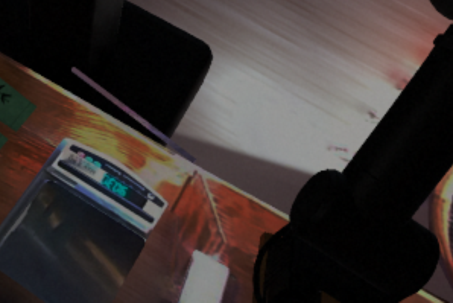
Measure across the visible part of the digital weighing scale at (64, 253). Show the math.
Actual span ≈ 17.9 cm
Edges: (15, 220), (121, 287)
Span in the image = sqrt((121 - 15)^2 + (287 - 220)^2) = 125 px
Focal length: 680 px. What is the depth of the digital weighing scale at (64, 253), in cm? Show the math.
Depth = focal length * actual span / span in the image = 680 * 17.9 / 125 = 97.4 cm
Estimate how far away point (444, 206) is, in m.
1.478
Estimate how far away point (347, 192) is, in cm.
62.5
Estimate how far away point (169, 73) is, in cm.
170.3
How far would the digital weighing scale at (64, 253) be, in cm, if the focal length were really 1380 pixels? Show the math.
Depth = focal length * actual span / span in the image = 1380 * 17.9 / 125 = 197.6 cm
